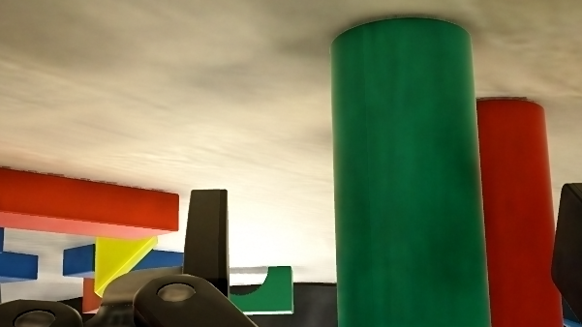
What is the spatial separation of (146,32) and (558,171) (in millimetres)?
186

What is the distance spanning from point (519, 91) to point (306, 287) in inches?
18.99

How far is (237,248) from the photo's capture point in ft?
1.615

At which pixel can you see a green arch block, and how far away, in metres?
[266, 298], 0.573 metres

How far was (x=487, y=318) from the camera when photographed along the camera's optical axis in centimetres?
16.2

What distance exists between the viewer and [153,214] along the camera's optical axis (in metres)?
0.323

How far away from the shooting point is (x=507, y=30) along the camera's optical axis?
177 mm

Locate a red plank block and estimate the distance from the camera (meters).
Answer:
(75, 202), 0.301 meters

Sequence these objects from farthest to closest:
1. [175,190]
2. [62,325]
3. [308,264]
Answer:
[308,264] → [175,190] → [62,325]

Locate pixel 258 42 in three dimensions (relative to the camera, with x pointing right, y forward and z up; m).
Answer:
(-0.007, 0.181, 0.025)

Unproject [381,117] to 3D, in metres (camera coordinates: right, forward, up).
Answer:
(0.017, 0.164, 0.009)

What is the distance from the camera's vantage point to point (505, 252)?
21.2cm

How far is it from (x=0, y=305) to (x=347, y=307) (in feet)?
0.224

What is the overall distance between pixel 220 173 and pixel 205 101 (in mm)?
85

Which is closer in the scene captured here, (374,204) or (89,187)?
(374,204)

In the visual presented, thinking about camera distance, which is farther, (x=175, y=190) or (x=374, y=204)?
(x=175, y=190)

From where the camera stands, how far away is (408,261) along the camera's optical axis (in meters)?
0.157

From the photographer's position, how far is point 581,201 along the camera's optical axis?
6.21 inches

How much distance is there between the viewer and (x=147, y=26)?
0.564 ft
